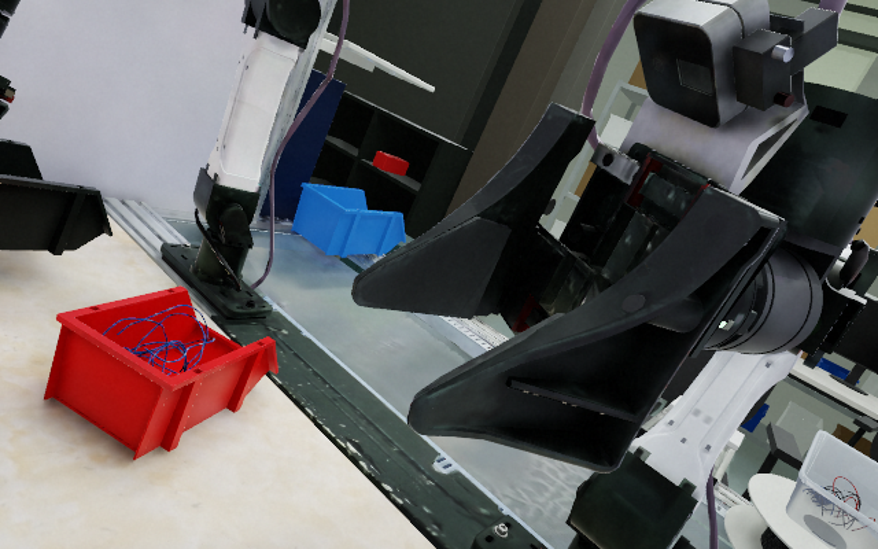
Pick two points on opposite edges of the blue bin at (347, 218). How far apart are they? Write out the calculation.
Real size ≈ 25.5 cm
Opposite edges: (295, 217), (404, 229)
Size in pixels = √((404 - 295)² + (229 - 217)²) = 110 px
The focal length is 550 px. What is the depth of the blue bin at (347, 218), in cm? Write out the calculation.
Distance = focal length · real size / size in pixels = 550 · 25.5 / 110 = 127.5 cm
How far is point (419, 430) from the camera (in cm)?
17.7
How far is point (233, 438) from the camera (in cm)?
52.2
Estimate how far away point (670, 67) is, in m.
0.206
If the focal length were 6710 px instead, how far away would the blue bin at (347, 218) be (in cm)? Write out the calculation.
Distance = focal length · real size / size in pixels = 6710 · 25.5 / 110 = 1555.5 cm
